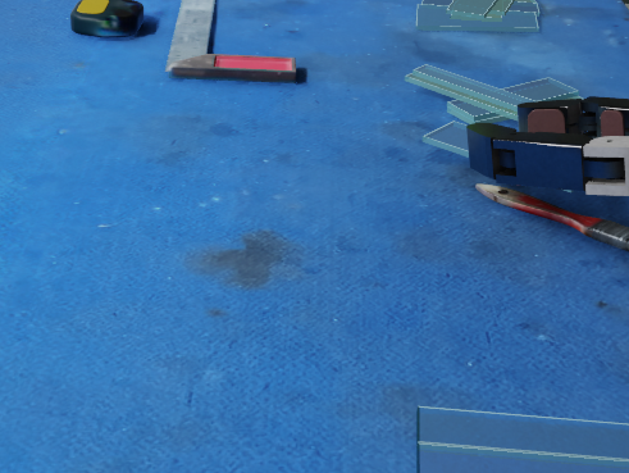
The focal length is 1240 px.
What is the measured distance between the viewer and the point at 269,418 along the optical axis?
729 millimetres

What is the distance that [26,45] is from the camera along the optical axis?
4.193 feet

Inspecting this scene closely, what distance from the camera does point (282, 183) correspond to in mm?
1015

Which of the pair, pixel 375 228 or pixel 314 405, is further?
pixel 375 228

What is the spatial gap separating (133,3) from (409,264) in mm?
588

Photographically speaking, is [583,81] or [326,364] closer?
[326,364]

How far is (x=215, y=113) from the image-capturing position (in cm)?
114.2

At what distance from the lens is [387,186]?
102.1 centimetres

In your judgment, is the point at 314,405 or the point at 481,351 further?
the point at 481,351

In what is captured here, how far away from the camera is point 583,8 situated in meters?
1.508

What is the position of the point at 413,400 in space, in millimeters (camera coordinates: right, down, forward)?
(60, 100, 752)

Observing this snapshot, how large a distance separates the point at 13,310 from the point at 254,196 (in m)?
0.241

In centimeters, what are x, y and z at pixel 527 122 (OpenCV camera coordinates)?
(17.6, -9.5, 102.0)

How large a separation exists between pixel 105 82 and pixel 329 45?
262 mm

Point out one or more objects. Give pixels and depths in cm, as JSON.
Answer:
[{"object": "clear glass strip", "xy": [542, 472], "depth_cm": 68.7}]

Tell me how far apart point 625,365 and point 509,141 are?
0.667ft

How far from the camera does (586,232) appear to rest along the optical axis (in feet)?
3.119

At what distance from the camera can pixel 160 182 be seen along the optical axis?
1.005 meters
